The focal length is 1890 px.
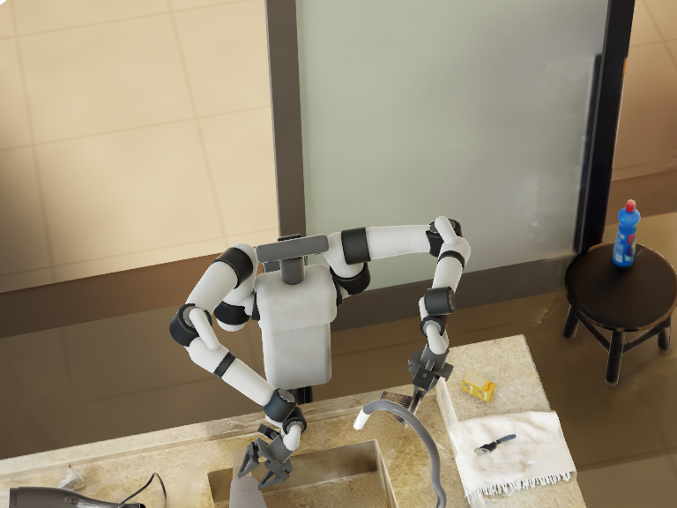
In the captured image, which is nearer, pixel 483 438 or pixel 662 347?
pixel 483 438

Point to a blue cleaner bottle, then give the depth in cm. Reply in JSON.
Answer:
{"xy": [625, 258], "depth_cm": 595.8}

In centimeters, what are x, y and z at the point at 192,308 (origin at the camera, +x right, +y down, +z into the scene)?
(-34.5, 12.8, 445.4)

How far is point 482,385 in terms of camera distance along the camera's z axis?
4586 millimetres

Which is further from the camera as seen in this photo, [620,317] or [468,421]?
[620,317]

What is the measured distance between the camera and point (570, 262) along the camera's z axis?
237.57 inches

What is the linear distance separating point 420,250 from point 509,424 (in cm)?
47.6

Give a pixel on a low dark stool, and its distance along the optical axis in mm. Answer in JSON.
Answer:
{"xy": [601, 291], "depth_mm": 5947}

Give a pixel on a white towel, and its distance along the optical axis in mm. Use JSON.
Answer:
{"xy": [534, 451], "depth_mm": 4498}

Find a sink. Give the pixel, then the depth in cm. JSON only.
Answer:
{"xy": [364, 454], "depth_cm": 474.9}

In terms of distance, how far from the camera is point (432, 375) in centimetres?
435.7

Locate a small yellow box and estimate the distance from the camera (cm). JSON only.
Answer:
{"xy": [469, 383], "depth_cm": 459.3}

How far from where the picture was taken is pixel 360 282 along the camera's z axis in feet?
15.451

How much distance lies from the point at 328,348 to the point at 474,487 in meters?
0.637

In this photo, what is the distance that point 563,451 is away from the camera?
4.496 m

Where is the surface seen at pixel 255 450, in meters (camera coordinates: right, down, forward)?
(-0.199, 0.469, 4.505)

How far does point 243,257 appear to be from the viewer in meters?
4.599

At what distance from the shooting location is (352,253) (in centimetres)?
462.3

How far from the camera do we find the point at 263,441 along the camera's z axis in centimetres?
451.9

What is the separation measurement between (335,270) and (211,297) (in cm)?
35.3

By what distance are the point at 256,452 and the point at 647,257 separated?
1.993m

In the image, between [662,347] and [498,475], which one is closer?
[498,475]
